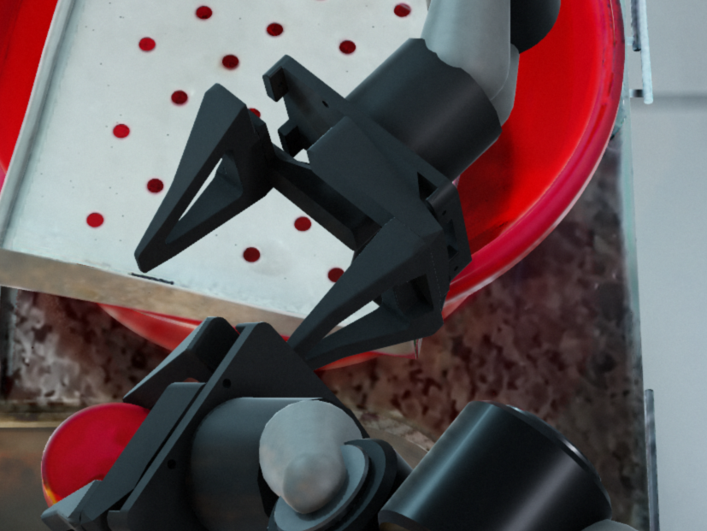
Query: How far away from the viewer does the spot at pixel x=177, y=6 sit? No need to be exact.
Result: Roughly 6 feet from the viewpoint.
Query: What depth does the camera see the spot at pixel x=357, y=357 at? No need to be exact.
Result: Approximately 6 feet.
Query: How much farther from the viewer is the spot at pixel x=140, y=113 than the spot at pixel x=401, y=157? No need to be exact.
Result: About 1 foot further away.
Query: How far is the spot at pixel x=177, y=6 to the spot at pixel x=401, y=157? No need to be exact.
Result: Around 1 foot, point to point.
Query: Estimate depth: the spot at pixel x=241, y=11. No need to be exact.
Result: Somewhere near 6 feet.
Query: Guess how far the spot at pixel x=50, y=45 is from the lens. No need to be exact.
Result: I'd say 6 feet.
